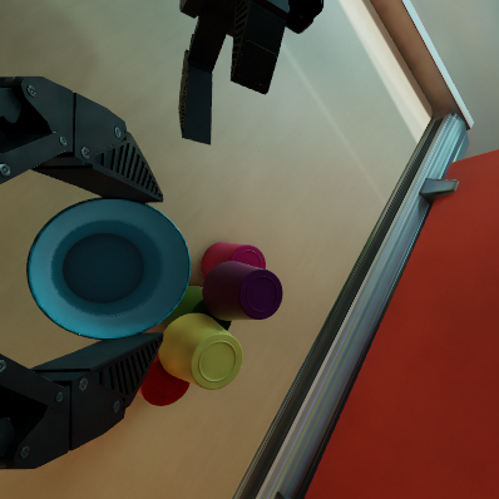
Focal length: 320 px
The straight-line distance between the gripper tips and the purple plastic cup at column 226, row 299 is 6 inches.
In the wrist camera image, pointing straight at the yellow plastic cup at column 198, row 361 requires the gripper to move down.
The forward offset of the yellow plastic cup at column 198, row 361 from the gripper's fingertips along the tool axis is 4 inches.
